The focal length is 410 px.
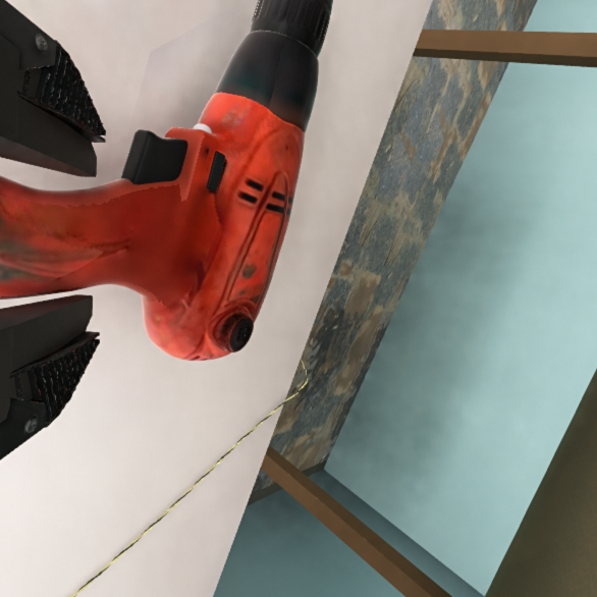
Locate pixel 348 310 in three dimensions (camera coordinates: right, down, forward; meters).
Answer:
(0.207, 0.001, 2.076)

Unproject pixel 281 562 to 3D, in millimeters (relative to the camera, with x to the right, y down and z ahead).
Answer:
(-108, 1016, 1821)

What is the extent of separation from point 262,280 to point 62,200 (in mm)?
112

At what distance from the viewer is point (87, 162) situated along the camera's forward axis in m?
0.156

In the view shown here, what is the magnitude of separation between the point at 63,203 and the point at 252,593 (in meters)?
1.791

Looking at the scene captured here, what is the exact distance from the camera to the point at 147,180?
0.568ft

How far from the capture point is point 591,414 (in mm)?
923

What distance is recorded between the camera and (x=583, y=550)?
1.836ft

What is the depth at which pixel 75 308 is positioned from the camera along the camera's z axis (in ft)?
0.518

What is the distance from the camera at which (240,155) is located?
196 mm

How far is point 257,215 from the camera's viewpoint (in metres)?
0.209

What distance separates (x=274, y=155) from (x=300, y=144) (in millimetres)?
23

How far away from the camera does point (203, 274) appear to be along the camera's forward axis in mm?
205

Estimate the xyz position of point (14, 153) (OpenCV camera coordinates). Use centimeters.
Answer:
(-9.5, -5.0, 11.9)

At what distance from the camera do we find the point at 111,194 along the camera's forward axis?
161 millimetres
